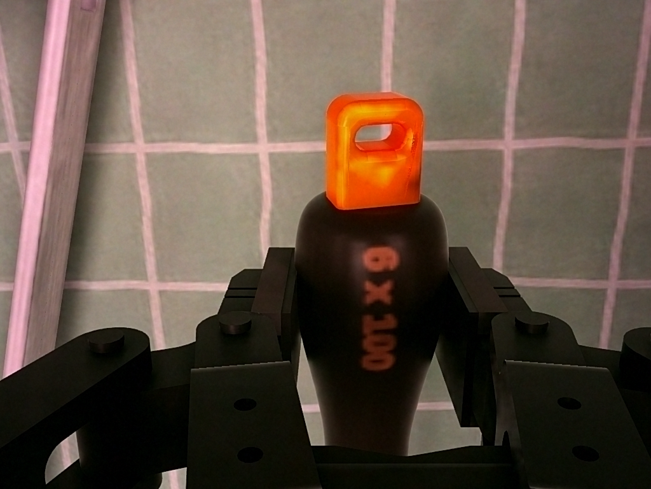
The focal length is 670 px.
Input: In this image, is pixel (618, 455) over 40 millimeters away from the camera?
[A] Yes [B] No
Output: A
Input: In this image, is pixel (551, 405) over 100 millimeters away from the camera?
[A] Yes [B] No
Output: B
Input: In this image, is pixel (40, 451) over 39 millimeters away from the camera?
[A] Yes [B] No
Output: A
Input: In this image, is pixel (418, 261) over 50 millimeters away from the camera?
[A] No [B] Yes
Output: B
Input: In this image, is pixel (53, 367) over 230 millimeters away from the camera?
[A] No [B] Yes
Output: A
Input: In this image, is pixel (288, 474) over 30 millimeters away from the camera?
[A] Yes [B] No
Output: A
